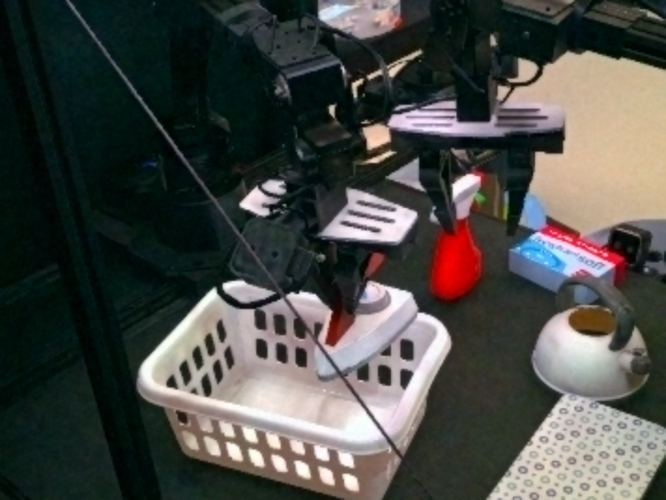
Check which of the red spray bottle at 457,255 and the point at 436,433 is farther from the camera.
For the red spray bottle at 457,255 versus the point at 436,433, the deeper object is the red spray bottle at 457,255.

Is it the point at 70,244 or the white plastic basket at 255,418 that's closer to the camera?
Between the point at 70,244 and the white plastic basket at 255,418, the one closer to the camera is the point at 70,244.

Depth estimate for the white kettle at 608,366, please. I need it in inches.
The depth at the white kettle at 608,366 is 37.1 inches.

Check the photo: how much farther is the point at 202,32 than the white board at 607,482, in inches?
Relative to the camera, the point at 202,32 is deeper than the white board at 607,482 by 8.1 inches.

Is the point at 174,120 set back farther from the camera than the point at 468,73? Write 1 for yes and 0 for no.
1

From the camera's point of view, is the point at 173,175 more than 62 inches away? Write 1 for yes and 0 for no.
0

